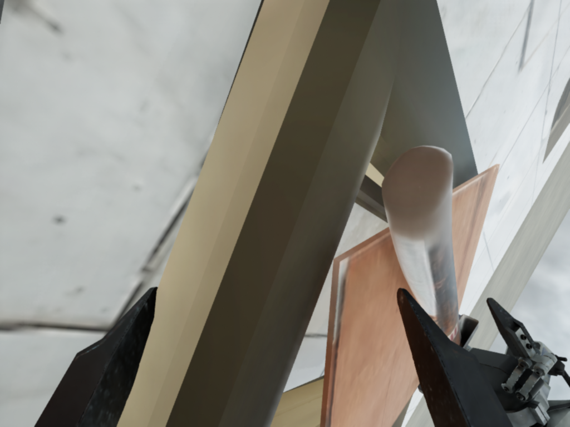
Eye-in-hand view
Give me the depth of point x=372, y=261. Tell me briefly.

Point x=372, y=261 sits 13.7 centimetres from the camera.

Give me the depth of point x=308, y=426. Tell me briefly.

Point x=308, y=426 sits 24.6 centimetres from the camera.

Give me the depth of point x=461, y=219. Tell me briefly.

Point x=461, y=219 sits 23.6 centimetres from the camera.

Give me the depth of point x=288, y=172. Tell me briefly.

Point x=288, y=172 sits 10.6 centimetres from the camera.

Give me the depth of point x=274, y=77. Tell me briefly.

Point x=274, y=77 sits 11.6 centimetres from the camera.

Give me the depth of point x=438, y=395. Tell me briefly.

Point x=438, y=395 sits 9.5 centimetres from the camera.

